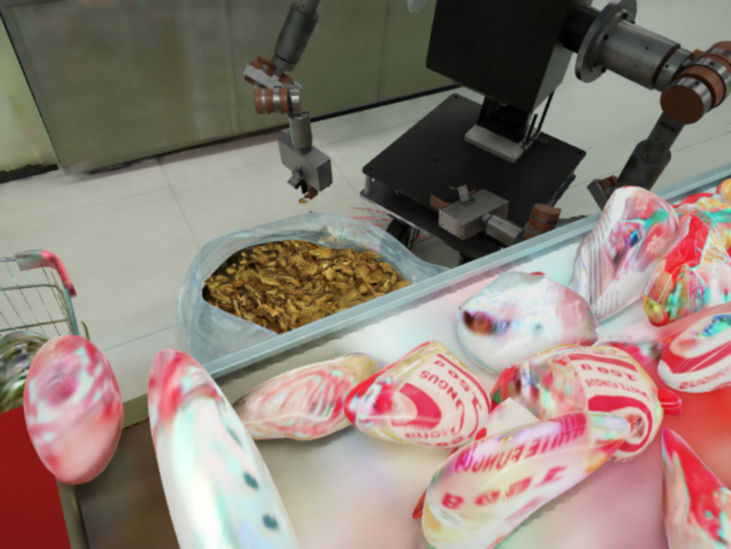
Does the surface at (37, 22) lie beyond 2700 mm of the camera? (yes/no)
No.
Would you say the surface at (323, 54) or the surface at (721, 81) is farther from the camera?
The surface at (323, 54).
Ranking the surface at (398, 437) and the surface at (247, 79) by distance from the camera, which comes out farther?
The surface at (247, 79).
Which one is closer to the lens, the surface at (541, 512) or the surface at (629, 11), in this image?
The surface at (541, 512).
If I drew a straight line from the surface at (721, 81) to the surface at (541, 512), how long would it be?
888 mm.
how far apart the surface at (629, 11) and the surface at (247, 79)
913 mm.
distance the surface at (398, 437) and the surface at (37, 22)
1627 mm.
